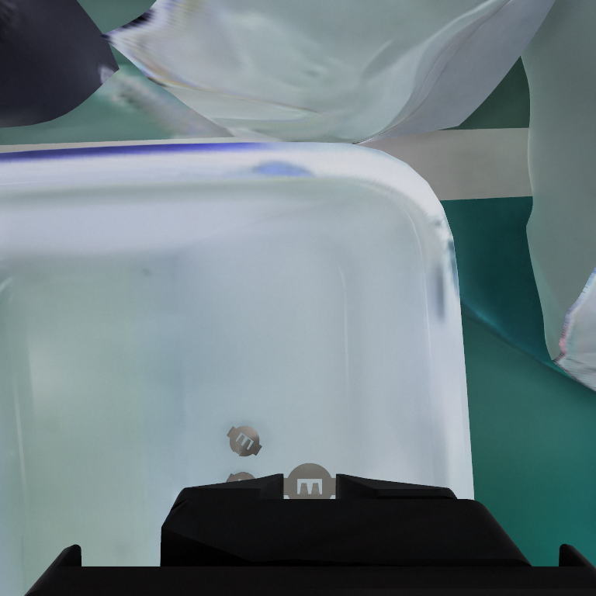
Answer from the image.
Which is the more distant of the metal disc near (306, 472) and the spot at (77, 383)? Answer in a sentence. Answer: For the metal disc near (306, 472) versus the spot at (77, 383), the deeper object is the spot at (77, 383).
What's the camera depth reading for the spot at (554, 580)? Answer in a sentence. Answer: The camera's distance to the spot at (554, 580) comes out to 0.079 meters.
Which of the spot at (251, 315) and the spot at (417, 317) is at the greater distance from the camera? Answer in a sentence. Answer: When the spot at (251, 315) and the spot at (417, 317) are compared by camera distance, the farther is the spot at (251, 315).
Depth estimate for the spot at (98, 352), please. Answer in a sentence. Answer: Measured from the camera, the spot at (98, 352) is 0.293 meters away.
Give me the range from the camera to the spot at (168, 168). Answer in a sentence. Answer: The spot at (168, 168) is at a depth of 0.196 meters.
